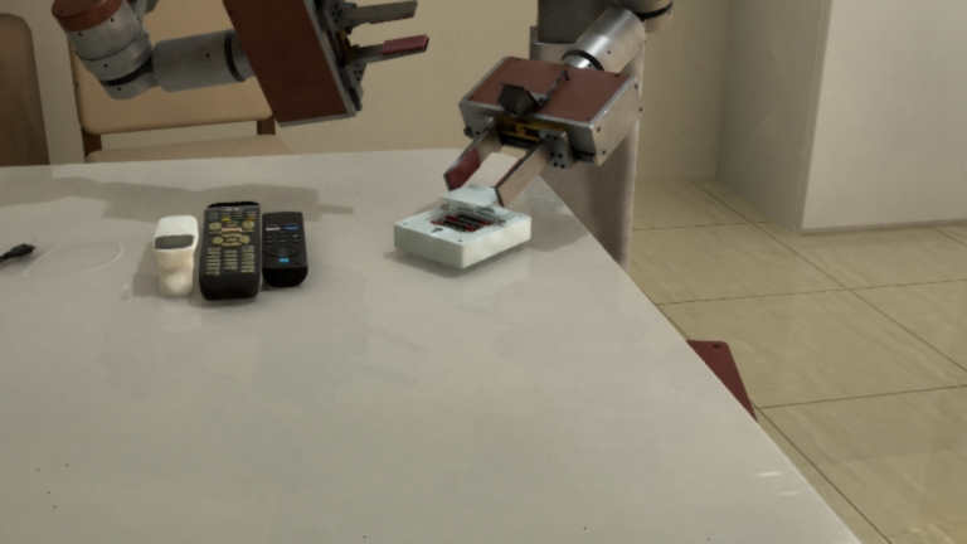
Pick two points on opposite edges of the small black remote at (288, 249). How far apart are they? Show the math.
Real span ≈ 3.7 cm
Edge pixels: (261, 249), (305, 249)
Span in the image = 305 - 261 = 44 px
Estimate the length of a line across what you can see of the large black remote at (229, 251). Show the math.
Real span ≈ 5.1 cm
Edge pixels: (200, 251), (261, 251)
Span in the image = 261 - 200 = 61 px
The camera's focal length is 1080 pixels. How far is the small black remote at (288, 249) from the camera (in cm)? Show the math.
Distance = focal length * real span / span in the image = 1080 * 3.7 / 44 = 90.8 cm
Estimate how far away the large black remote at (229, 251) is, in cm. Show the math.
Distance = focal length * real span / span in the image = 1080 * 5.1 / 61 = 90.3 cm
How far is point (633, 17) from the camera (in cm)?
108.0
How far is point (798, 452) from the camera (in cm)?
212.5
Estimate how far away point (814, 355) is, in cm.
252.3
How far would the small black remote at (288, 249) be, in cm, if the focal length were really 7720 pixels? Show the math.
Distance = focal length * real span / span in the image = 7720 * 3.7 / 44 = 649.2 cm
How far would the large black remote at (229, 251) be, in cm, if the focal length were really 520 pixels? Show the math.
Distance = focal length * real span / span in the image = 520 * 5.1 / 61 = 43.5 cm
